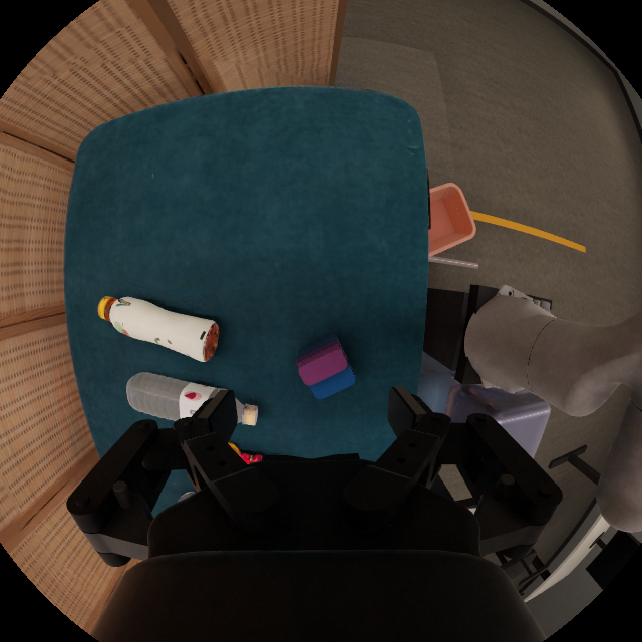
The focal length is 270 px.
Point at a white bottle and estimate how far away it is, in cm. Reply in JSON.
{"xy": [125, 319], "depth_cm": 33.0}
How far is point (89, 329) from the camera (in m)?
0.391
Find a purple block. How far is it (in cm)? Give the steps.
Position in the image: (318, 364)
Endpoints: (299, 374), (344, 353)
Size in the image = √((344 - 299)² + (374 - 353)²) = 50 px
Actual size ≈ 6.4 cm
Depth = focal length × actual size / size in the image = 270 × 6.4 / 50 = 34.6 cm
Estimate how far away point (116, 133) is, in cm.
32.9
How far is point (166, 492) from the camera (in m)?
0.457
